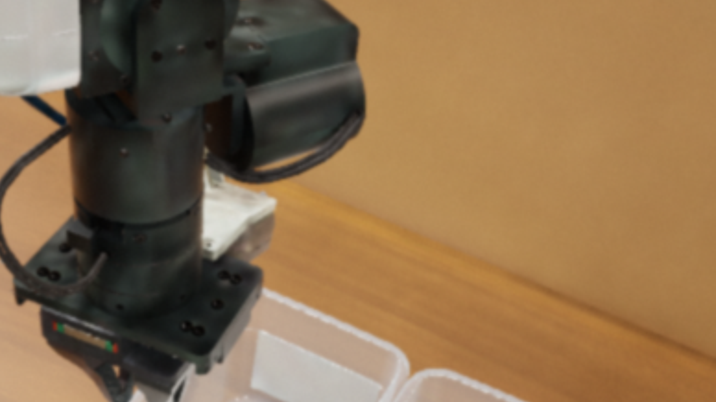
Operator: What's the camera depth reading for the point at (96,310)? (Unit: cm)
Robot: approx. 48.4 centimetres
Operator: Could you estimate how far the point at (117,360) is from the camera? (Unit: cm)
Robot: approx. 49.0 centimetres
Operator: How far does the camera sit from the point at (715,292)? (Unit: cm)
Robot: approx. 83.0 centimetres
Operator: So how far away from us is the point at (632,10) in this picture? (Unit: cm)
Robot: approx. 74.3 centimetres
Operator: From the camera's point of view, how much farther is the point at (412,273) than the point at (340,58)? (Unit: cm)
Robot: approx. 42.1 centimetres
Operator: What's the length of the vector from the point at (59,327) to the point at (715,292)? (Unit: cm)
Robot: approx. 52.8 centimetres
